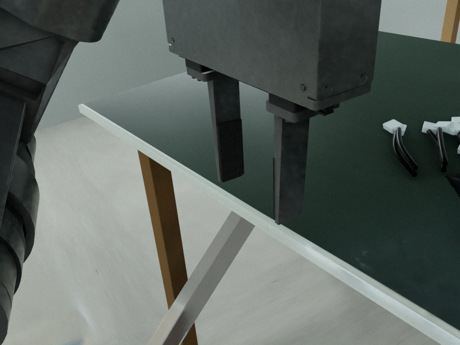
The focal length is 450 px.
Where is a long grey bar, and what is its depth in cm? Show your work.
Position in the image: (217, 261)
Edges: (189, 277), (213, 292)
Size in the image = √((213 - 189)² + (292 - 277)²) = 28 px
True size ≈ 5.1 cm
Depth = focal length × true size / size in the image = 450 × 5.1 / 28 = 82.0 cm
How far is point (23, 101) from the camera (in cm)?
25.4
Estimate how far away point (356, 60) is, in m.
0.238
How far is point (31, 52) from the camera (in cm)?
24.6
